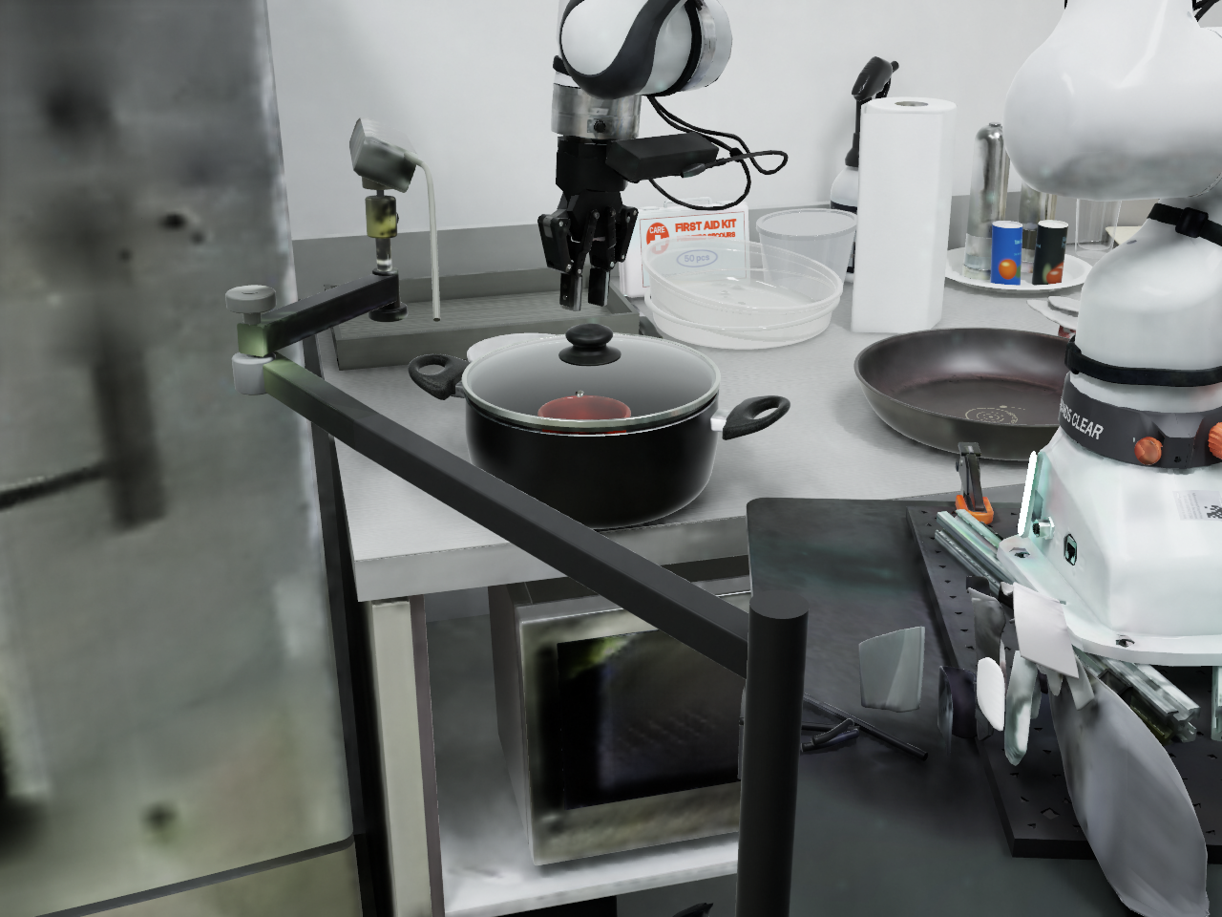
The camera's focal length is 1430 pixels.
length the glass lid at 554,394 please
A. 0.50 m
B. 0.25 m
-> B
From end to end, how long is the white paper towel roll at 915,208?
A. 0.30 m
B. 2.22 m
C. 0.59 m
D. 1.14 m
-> A
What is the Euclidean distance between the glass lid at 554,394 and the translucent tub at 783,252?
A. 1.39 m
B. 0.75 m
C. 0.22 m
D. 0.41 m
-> B
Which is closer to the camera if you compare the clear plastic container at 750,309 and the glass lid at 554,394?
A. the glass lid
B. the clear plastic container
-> A
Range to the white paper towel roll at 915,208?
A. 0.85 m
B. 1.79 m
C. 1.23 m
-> B
